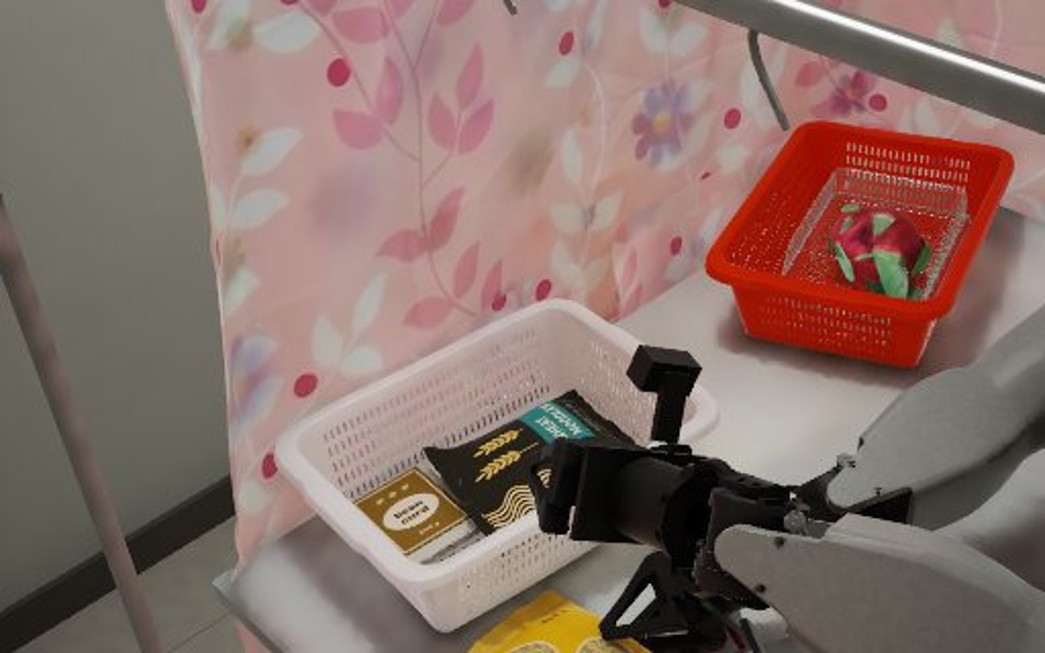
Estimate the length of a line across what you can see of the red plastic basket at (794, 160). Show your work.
Physical size ≈ 25.8 cm
Edge pixels: (735, 213), (973, 261)
Size in the image = √((973 - 735)² + (261 - 213)²) = 243 px
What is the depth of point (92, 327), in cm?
214.4
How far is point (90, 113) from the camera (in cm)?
199.8
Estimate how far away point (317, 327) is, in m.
1.317
